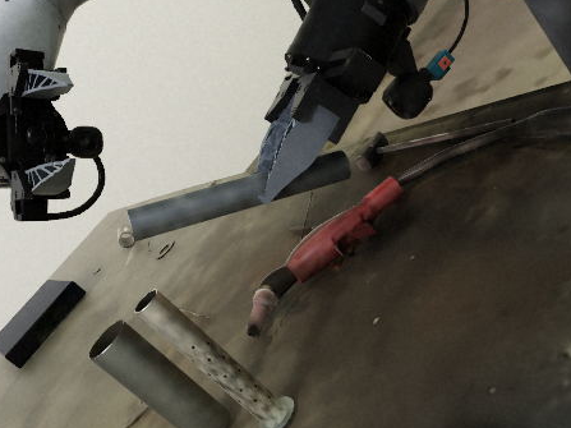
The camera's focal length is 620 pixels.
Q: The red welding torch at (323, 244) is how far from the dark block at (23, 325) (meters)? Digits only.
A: 0.897
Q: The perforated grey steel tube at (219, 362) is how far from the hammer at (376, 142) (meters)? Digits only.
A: 0.369
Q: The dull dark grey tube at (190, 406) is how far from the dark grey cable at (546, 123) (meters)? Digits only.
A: 0.377
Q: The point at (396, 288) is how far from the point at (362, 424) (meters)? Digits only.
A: 0.132
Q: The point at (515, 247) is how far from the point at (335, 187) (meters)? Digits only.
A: 0.340
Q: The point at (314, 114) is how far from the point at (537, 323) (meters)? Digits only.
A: 0.194
